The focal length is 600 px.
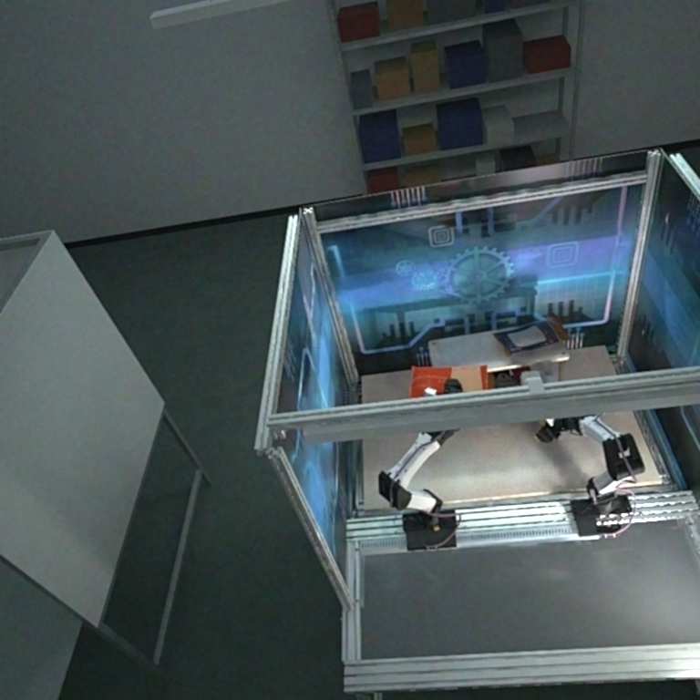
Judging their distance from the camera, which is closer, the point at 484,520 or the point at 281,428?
the point at 281,428

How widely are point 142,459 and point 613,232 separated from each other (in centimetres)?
220.5

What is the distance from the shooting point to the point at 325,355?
2.28m

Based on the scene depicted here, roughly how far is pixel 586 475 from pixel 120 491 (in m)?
1.87

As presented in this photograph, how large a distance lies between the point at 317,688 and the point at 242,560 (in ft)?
2.48

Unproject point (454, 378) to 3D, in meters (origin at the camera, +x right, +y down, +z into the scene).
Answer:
(0.360, 0.099, 2.051)

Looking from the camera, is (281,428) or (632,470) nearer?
(281,428)

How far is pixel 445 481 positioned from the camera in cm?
233.3

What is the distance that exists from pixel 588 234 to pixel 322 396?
1176mm

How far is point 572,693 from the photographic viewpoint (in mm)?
2412

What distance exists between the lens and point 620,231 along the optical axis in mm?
2239

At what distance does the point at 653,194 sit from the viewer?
2.10 meters

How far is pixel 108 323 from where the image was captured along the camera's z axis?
8.441 feet

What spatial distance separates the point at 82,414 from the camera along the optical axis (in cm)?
230.2

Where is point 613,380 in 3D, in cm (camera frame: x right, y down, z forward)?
(58.1, 6.7, 131.1)

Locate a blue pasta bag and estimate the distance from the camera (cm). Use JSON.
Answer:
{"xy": [512, 344], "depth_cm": 223.0}

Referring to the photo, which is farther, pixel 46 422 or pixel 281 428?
pixel 46 422

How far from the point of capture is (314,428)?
140.7cm
